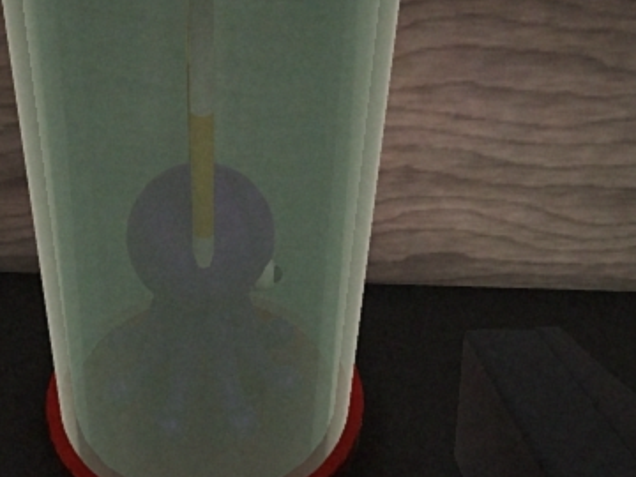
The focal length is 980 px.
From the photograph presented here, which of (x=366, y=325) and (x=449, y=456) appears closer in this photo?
(x=449, y=456)

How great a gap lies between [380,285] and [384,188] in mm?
26

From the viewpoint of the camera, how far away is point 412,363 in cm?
19.8

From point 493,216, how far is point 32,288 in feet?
0.321

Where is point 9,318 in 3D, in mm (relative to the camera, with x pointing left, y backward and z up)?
(63, -199, -17)

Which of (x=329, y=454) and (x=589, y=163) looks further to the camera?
(x=589, y=163)

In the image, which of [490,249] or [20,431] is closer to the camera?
[20,431]

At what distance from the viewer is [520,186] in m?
0.199

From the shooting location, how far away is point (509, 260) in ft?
0.695

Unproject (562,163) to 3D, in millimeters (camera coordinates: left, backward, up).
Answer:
(-48, -196, 15)

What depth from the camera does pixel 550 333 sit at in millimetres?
135

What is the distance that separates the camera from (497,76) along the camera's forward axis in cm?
18.3

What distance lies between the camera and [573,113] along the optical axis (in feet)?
0.619

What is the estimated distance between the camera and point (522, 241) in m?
0.209

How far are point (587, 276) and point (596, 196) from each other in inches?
0.85

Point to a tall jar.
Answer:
[182,271]

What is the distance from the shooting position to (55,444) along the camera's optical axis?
16.8 centimetres

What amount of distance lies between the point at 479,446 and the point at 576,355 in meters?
0.017
